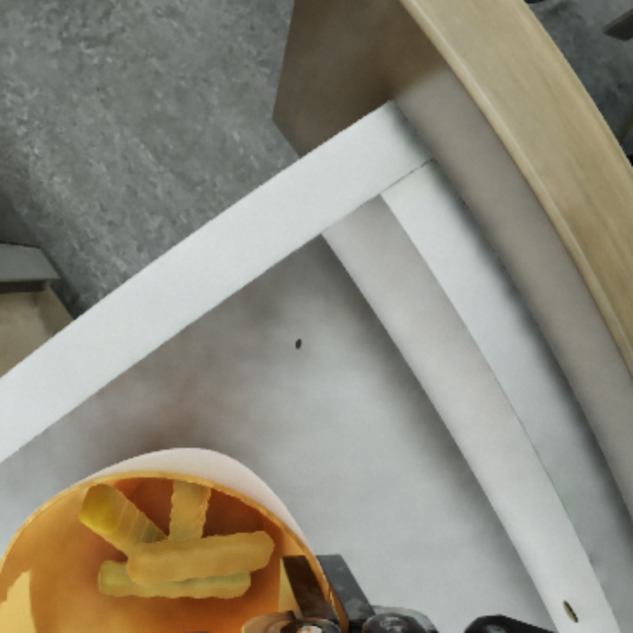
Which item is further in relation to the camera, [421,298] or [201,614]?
[201,614]

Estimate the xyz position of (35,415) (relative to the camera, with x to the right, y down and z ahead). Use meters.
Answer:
(-0.053, 0.018, 0.119)

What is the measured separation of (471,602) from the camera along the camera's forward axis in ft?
0.753

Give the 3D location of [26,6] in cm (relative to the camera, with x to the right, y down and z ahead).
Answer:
(-39.7, -47.4, 86.7)

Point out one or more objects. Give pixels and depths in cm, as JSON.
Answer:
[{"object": "toy chip", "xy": [161, 568], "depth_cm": 17.0}]

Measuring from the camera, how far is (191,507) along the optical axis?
0.549ft

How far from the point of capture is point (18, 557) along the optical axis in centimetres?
13.5

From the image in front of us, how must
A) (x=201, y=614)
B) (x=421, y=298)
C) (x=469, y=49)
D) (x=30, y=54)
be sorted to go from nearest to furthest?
(x=469, y=49) < (x=421, y=298) < (x=201, y=614) < (x=30, y=54)

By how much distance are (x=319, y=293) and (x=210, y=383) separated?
1.79 inches

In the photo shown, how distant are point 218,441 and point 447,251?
119 mm

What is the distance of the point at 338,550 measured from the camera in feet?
0.730

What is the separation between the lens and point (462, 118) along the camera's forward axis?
10.3 cm

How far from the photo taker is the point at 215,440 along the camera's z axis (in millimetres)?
216

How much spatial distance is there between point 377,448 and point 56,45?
34.42 inches

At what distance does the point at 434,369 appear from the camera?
0.183 m

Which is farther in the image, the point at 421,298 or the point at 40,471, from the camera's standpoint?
the point at 40,471

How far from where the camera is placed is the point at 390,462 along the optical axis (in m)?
0.223

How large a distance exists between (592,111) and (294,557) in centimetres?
11.6
